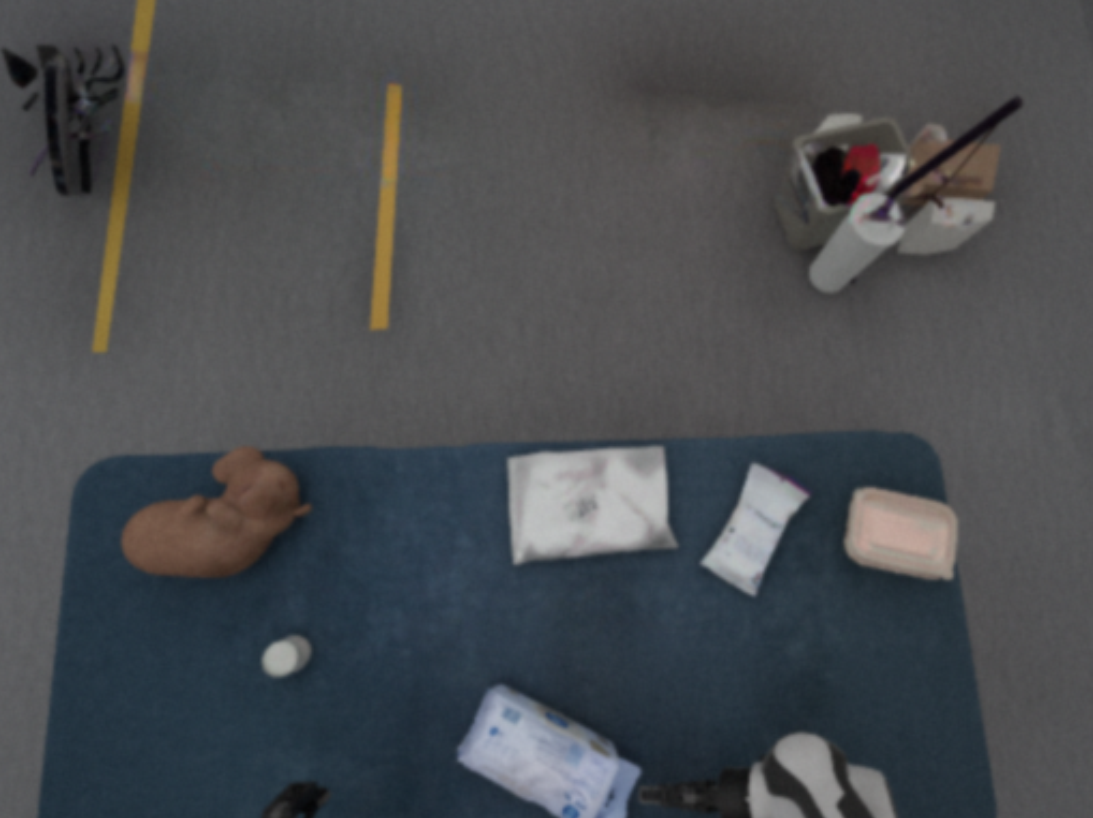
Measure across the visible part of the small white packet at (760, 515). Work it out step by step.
Physical size: about 21.5 cm
Edge pixels: (725, 579), (784, 474)
Apparent size = sqrt((784 - 725)^2 + (579 - 474)^2) = 120 px
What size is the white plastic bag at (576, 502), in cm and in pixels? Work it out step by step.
Physical size: about 27.6 cm
Edge pixels: (509, 510), (667, 493)
Apparent size = sqrt((667 - 509)^2 + (510 - 493)^2) = 159 px
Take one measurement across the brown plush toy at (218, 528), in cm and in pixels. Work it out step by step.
Physical size: about 12.8 cm
Edge pixels: (197, 496), (244, 568)
Apparent size = sqrt((244 - 197)^2 + (568 - 496)^2) = 86 px
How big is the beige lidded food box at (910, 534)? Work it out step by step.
Physical size: about 19.0 cm
Edge pixels: (848, 522), (955, 543)
Apparent size = sqrt((955 - 848)^2 + (543 - 522)^2) = 109 px
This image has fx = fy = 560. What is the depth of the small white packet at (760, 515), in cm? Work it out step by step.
Distance from the camera = focal length * physical size / apparent size = 560 * 21.5 / 120 = 100.3 cm
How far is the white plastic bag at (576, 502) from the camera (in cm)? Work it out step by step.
Distance from the camera = focal length * physical size / apparent size = 560 * 27.6 / 159 = 97.2 cm
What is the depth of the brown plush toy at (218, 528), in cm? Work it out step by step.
Distance from the camera = focal length * physical size / apparent size = 560 * 12.8 / 86 = 83.3 cm
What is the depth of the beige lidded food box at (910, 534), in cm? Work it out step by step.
Distance from the camera = focal length * physical size / apparent size = 560 * 19.0 / 109 = 97.6 cm
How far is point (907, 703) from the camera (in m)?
0.986
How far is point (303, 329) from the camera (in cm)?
174.8
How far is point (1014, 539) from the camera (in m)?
1.845
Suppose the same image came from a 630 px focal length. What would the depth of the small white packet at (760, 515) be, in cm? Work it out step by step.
Distance from the camera = focal length * physical size / apparent size = 630 * 21.5 / 120 = 112.9 cm
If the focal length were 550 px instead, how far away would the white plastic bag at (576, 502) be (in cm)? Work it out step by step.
Distance from the camera = focal length * physical size / apparent size = 550 * 27.6 / 159 = 95.5 cm
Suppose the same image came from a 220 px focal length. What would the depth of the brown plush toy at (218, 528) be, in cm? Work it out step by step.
Distance from the camera = focal length * physical size / apparent size = 220 * 12.8 / 86 = 32.7 cm
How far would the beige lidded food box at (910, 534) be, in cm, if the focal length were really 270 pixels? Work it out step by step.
Distance from the camera = focal length * physical size / apparent size = 270 * 19.0 / 109 = 47.1 cm
